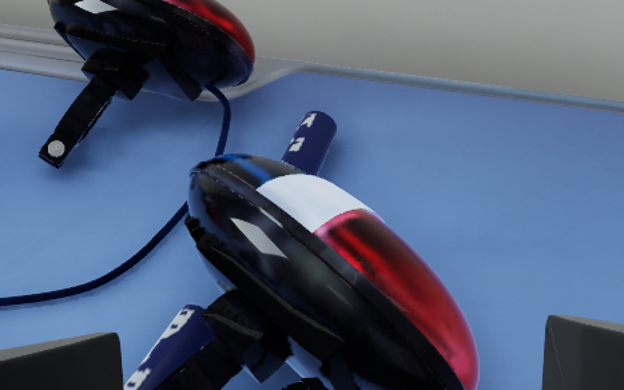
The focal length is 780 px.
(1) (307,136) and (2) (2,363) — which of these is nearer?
(2) (2,363)

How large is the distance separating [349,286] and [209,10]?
15.7 centimetres

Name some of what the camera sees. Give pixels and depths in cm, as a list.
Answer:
- blue battery (321, 132): 28.1 cm
- black siren light (318, 262): 18.2 cm
- cable (152, 241): 27.0 cm

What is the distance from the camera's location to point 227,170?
0.214m

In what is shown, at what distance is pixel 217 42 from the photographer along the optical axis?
0.293 metres

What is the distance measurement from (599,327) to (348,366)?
0.105 meters

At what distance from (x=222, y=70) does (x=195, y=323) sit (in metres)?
0.112

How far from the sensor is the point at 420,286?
17.7 cm

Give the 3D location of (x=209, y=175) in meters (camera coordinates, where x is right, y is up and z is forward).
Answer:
(-0.028, 0.005, 0.215)

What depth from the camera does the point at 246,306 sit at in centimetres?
19.8

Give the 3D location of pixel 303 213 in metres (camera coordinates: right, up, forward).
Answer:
(-0.002, -0.004, 0.190)

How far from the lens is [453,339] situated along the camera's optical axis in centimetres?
17.3

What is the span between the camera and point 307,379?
172 millimetres

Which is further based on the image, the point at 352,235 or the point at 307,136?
the point at 307,136

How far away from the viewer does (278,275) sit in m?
0.189

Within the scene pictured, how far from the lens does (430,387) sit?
172 mm

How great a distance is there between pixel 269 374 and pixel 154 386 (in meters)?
0.033

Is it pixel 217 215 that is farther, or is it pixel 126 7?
pixel 126 7
